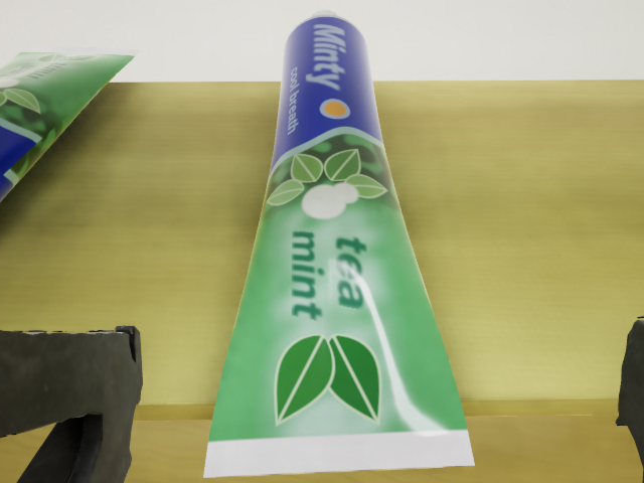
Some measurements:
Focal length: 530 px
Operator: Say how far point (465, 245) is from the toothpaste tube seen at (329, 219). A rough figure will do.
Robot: Roughly 5 centimetres.
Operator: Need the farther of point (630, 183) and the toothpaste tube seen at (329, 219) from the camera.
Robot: Point (630, 183).
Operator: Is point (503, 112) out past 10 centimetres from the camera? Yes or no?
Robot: Yes.
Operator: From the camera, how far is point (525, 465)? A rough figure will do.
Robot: Roughly 28 centimetres.
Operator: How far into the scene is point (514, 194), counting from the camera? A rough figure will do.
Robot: Roughly 17 centimetres.
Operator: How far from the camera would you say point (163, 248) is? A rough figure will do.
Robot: Roughly 15 centimetres.
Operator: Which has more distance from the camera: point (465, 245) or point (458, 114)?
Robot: Point (458, 114).
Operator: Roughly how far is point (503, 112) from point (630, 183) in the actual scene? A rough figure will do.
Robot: Roughly 5 centimetres.
